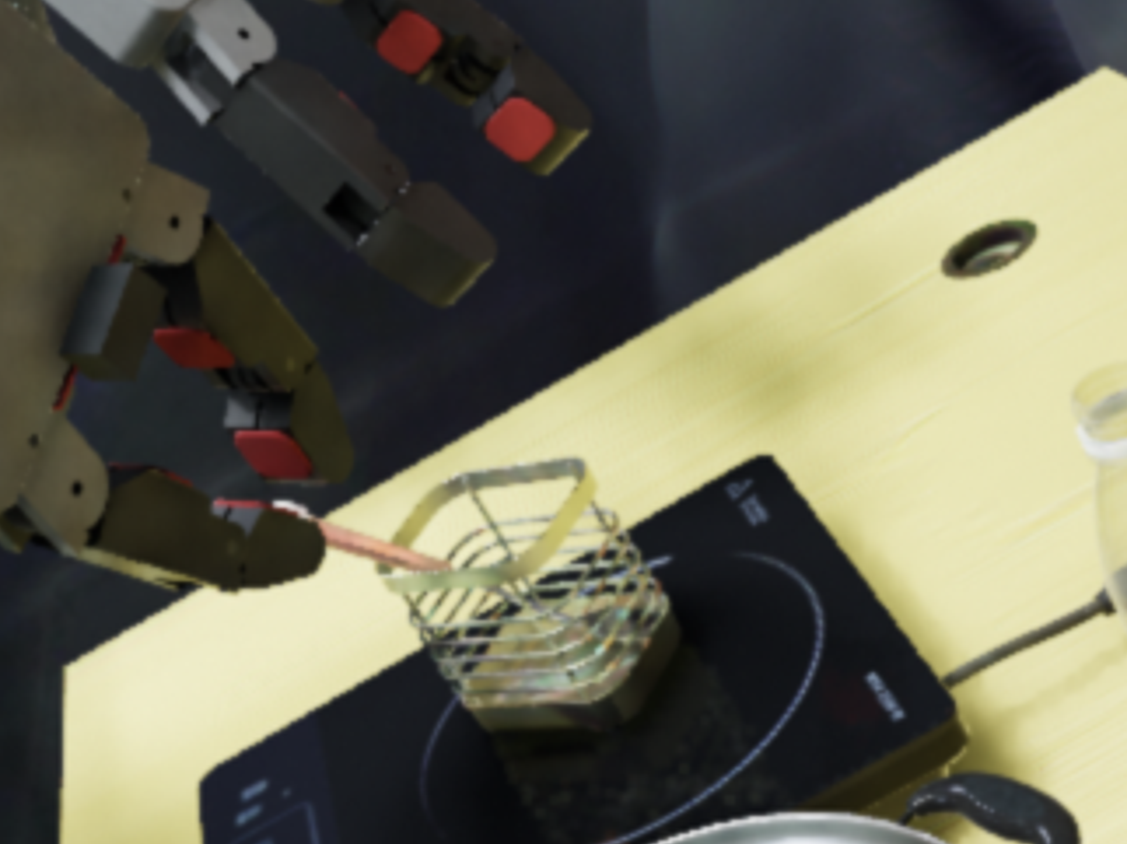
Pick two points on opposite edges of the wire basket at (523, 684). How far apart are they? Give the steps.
Physical size ≈ 14.3 cm
Opposite edges: (453, 476), (618, 728)
Apparent size = sqrt((618 - 453)^2 + (728 - 476)^2) = 301 px
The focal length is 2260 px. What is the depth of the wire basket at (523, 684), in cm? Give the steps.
Distance = focal length * physical size / apparent size = 2260 * 14.3 / 301 = 107.4 cm
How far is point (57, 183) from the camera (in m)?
0.89
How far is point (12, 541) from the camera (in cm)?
90.3
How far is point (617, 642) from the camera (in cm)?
104.8
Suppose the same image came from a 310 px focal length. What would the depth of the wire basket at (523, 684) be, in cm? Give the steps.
Distance = focal length * physical size / apparent size = 310 * 14.3 / 301 = 14.7 cm
